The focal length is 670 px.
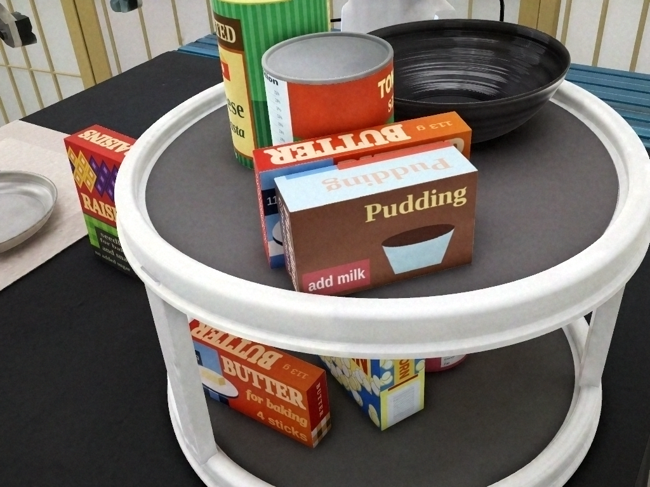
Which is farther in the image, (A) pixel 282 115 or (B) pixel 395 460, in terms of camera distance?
(B) pixel 395 460

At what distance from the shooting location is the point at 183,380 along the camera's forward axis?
36.6 cm

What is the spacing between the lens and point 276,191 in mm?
291

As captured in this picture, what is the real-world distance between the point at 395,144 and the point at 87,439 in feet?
1.01

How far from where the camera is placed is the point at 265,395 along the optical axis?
16.43 inches

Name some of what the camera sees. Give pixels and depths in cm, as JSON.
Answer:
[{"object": "butter box", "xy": [425, 134], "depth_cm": 30.7}, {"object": "can", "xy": [334, 64], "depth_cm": 31.8}, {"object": "pudding box", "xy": [361, 241], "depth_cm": 28.7}]

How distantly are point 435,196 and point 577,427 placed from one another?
21.1 cm

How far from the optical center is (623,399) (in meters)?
0.46

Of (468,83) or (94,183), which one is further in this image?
(94,183)

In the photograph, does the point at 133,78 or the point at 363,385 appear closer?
the point at 363,385

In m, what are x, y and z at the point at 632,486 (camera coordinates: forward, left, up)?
(0.406, -0.186, -0.147)

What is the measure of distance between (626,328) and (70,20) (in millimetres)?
1190

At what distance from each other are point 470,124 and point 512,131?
0.199ft

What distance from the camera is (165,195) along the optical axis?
384mm

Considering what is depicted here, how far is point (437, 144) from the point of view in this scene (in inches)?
12.00

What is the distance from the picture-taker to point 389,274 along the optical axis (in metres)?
0.30

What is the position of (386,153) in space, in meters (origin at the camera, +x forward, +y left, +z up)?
(0.302, -0.028, 0.040)

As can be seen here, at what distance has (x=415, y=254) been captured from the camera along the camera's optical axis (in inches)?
11.81
